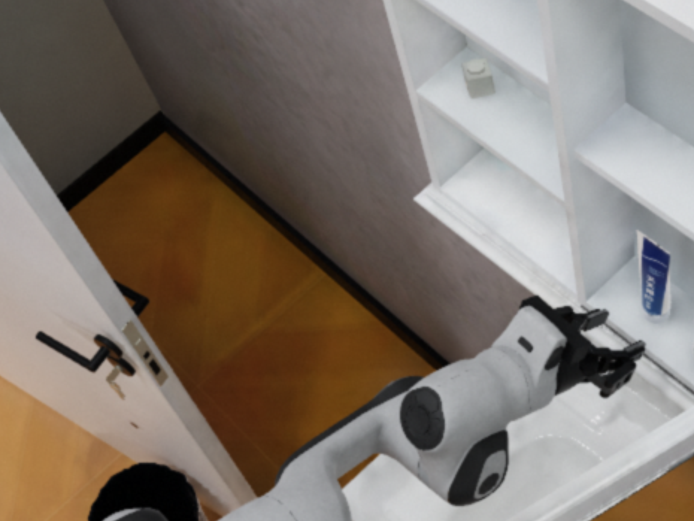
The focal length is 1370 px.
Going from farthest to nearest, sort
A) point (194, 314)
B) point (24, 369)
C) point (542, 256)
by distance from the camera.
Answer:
point (194, 314), point (24, 369), point (542, 256)

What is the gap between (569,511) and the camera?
966mm

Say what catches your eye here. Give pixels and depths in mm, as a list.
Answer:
- blue toothpaste tube (652,256): 1640 mm

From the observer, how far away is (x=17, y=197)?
1.889 m

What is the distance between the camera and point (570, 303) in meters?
1.828

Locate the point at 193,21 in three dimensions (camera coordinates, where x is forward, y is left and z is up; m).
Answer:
(2.800, 0.316, 0.491)

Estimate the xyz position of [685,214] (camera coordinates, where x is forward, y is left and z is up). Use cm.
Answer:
(145.7, -35.6, 4.9)

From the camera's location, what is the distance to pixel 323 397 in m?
3.202

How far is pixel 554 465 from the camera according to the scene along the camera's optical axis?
2.257 metres

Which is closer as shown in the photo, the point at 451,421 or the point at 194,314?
the point at 451,421

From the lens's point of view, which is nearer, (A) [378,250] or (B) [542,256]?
(B) [542,256]

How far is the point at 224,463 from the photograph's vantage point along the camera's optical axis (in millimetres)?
2683

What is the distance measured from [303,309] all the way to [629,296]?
1618 mm

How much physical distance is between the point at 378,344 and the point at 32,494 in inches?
35.34

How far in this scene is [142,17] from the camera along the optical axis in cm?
311.3

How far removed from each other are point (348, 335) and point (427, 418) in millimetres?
1767

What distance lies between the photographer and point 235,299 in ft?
11.134

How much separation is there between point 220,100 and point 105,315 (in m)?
1.045
